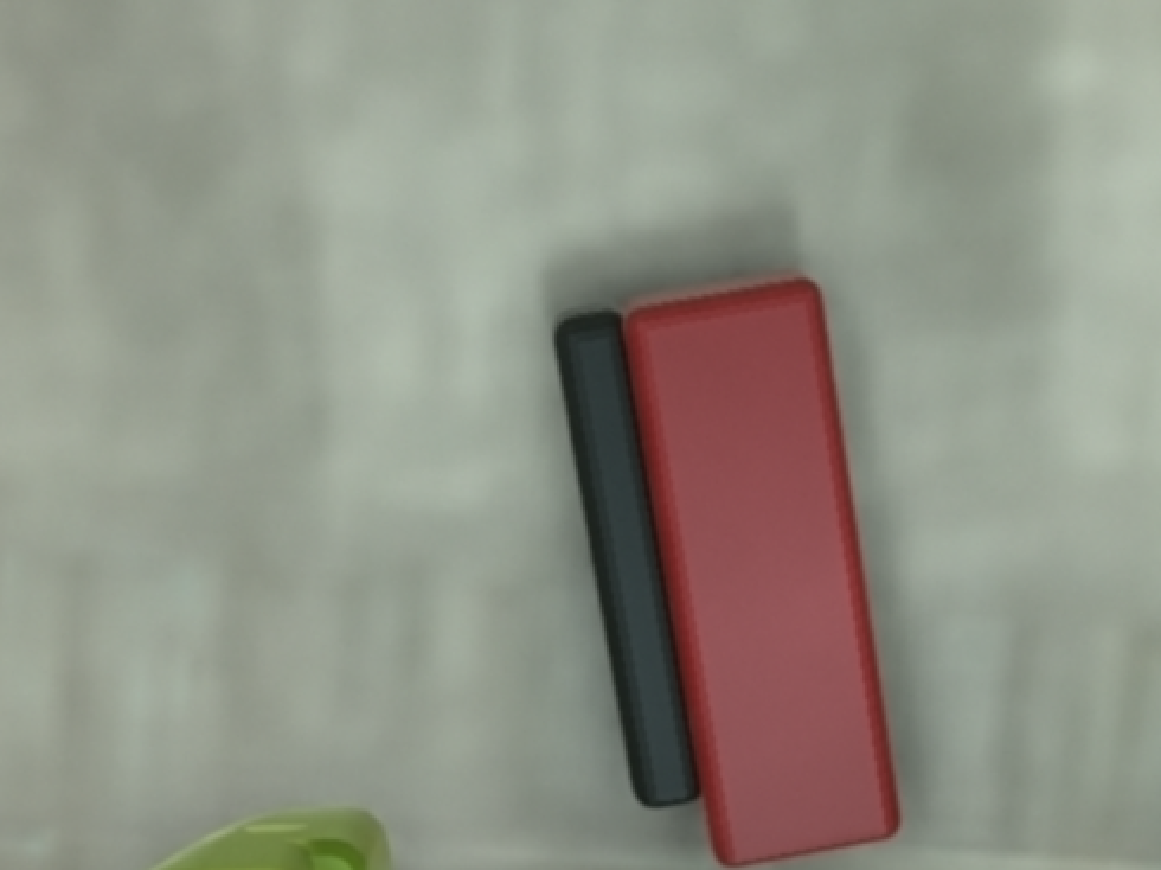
Question: From the camera, how far is the red block seen at 683,399, in inches? Roughly is fine. Digits only.
Answer: 4

Question: Does the red block seen at 683,399 have a width larger than 1 inch?
Answer: Nope

